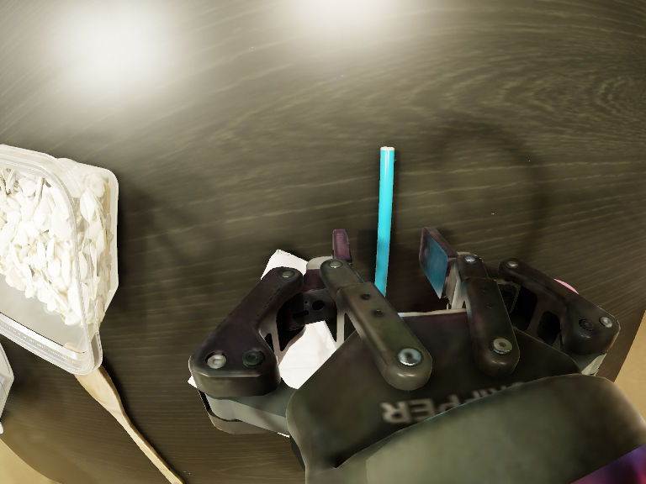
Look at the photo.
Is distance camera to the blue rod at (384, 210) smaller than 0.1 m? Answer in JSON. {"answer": false}
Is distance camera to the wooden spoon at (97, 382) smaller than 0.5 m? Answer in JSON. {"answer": true}
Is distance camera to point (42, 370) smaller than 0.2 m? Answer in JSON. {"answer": false}
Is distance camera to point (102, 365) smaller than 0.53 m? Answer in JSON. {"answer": true}
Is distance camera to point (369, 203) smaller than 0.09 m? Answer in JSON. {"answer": false}
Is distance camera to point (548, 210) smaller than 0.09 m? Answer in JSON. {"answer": false}
